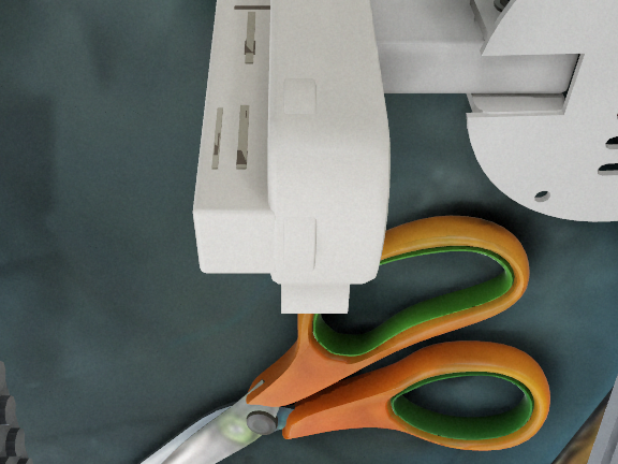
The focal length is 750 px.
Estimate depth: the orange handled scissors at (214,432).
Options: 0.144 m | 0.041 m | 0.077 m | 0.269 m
0.269 m
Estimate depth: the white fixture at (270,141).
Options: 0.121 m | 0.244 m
0.121 m
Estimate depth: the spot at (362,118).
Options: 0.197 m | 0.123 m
0.123 m
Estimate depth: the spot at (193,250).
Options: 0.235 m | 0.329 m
0.235 m
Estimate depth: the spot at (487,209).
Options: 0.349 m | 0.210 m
0.210 m
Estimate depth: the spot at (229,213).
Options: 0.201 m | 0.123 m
0.123 m
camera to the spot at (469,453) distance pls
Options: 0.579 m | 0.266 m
0.266 m
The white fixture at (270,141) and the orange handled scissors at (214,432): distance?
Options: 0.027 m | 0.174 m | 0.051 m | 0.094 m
0.174 m
